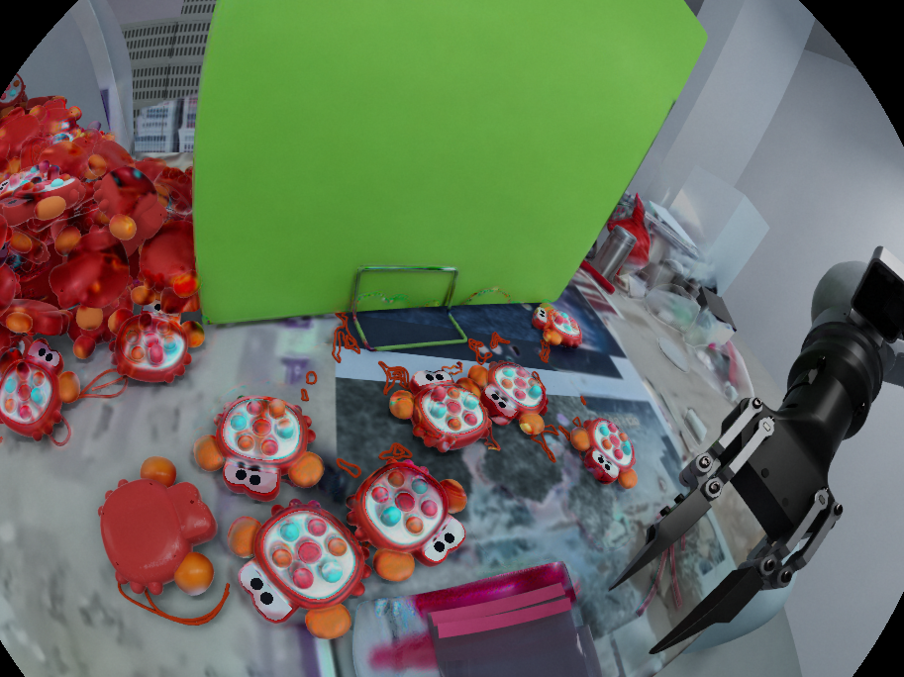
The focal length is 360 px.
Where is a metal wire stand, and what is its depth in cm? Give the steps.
Location: (400, 267)
Edge pixels: (403, 265), (411, 348)
Size in pixels = √((411 − 403)² + (348 − 265)²) = 83 px
True size ≈ 10.5 cm
Depth = focal length × true size ÷ size in pixels = 360 × 10.5 ÷ 83 = 45.5 cm
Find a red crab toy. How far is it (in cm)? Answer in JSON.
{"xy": [148, 335], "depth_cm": 27.2}
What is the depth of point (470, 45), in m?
0.241
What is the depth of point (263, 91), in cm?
20.8
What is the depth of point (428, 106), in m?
0.284
